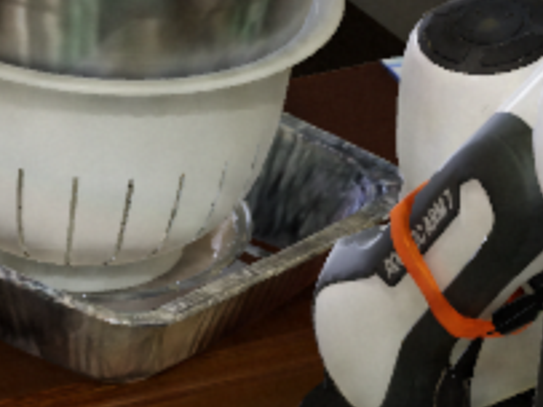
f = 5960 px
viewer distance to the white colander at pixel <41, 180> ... 3.07 metres
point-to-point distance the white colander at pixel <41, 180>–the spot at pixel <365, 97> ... 0.38 metres
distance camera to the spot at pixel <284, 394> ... 3.14 metres
